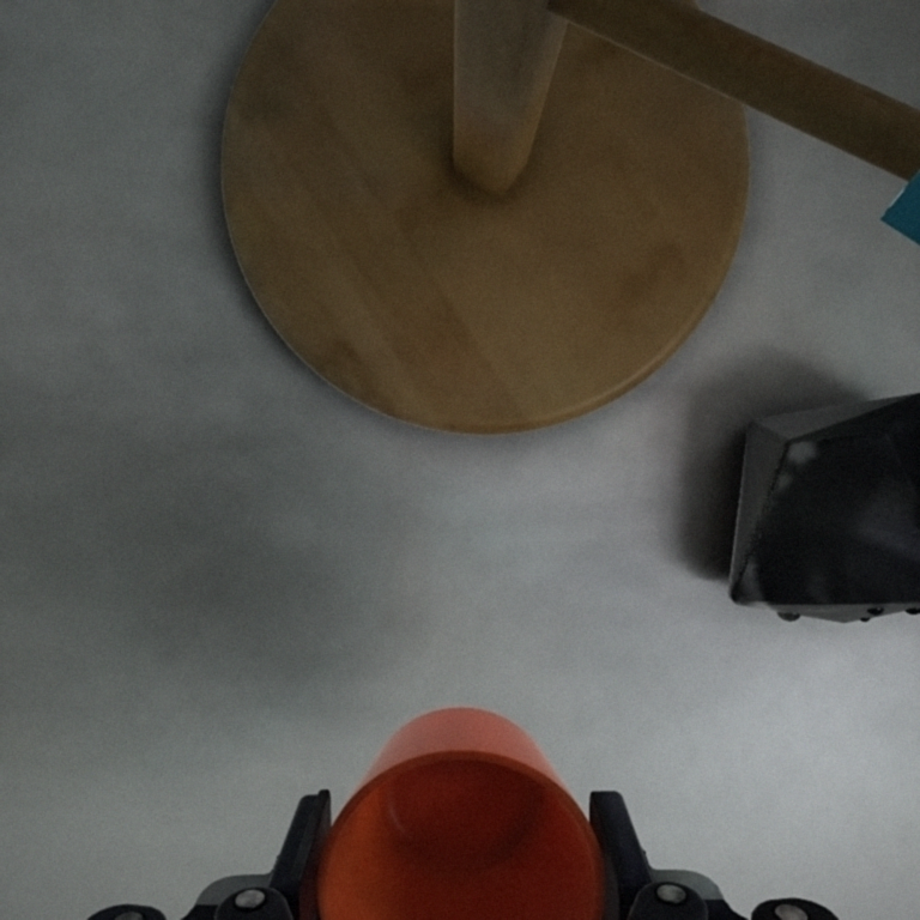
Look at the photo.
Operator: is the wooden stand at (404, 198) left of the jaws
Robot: yep
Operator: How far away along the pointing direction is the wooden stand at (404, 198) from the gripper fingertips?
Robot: That'd be 7.7 centimeters.
